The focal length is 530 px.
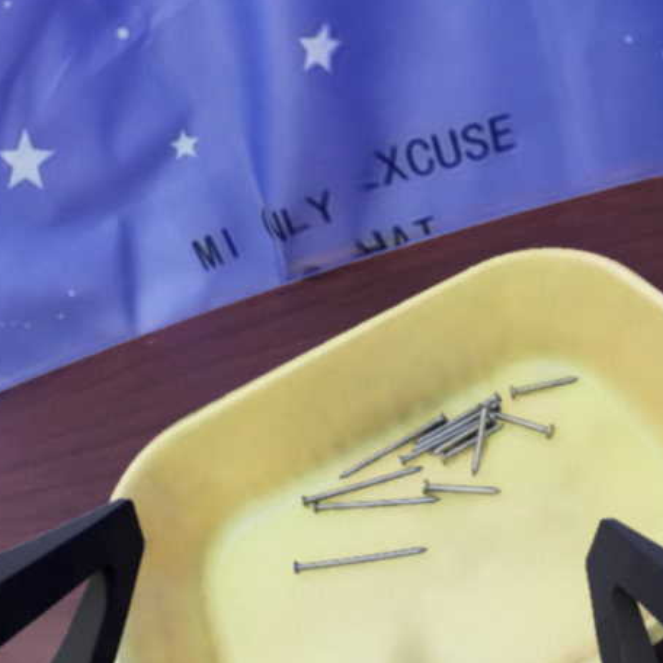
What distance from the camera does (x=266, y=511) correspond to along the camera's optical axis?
253 millimetres

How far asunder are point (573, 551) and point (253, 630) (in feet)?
0.47

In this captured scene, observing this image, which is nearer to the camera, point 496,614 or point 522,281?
point 496,614

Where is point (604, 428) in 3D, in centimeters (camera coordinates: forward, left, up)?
(21.5, -12.4, -4.4)

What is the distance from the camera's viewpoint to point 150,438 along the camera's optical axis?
334 mm

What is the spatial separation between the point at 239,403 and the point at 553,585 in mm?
152

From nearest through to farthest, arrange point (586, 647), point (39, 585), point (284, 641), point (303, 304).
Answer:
point (39, 585) → point (586, 647) → point (284, 641) → point (303, 304)

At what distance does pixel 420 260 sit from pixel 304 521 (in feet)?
0.66

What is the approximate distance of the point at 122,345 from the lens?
0.44 meters

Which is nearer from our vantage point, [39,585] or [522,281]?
[39,585]

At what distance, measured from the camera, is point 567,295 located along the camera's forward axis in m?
0.23

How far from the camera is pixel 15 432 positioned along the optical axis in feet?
1.35

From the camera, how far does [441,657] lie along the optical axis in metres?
0.17

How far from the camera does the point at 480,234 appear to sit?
0.36 meters

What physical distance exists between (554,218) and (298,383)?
0.23 metres

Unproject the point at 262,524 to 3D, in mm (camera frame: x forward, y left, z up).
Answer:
(250, 36, -96)

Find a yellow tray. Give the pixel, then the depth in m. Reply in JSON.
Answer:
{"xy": [503, 627], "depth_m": 0.172}

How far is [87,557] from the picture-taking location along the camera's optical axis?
0.273ft
